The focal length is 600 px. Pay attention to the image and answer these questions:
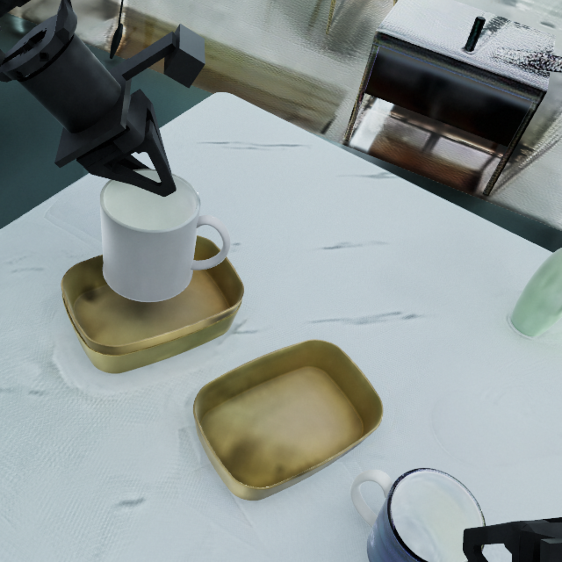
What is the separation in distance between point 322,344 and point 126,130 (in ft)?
0.934

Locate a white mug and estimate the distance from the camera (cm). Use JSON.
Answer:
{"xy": [137, 231], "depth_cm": 49.0}

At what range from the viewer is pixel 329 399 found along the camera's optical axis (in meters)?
0.611

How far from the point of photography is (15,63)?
0.436 m

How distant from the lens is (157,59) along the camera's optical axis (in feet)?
1.493

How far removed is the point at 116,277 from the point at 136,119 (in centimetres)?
14.3

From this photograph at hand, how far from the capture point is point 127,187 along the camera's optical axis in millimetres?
547

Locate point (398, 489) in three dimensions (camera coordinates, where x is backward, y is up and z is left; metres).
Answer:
(-0.476, -0.166, -0.093)

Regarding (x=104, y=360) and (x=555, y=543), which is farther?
(x=104, y=360)

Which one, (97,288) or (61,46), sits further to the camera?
(97,288)

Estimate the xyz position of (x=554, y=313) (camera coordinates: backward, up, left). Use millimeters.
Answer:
(-684, -38, -313)

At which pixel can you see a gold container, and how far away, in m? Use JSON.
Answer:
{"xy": [277, 400], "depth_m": 0.598}

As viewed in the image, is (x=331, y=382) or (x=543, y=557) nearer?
(x=543, y=557)

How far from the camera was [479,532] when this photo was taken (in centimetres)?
35.6

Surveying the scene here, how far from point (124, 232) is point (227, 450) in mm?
221

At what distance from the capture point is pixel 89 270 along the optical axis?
2.007 feet

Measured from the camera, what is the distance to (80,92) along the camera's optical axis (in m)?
0.453

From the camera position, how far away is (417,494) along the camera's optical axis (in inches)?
19.71

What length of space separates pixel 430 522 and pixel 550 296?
0.301 m
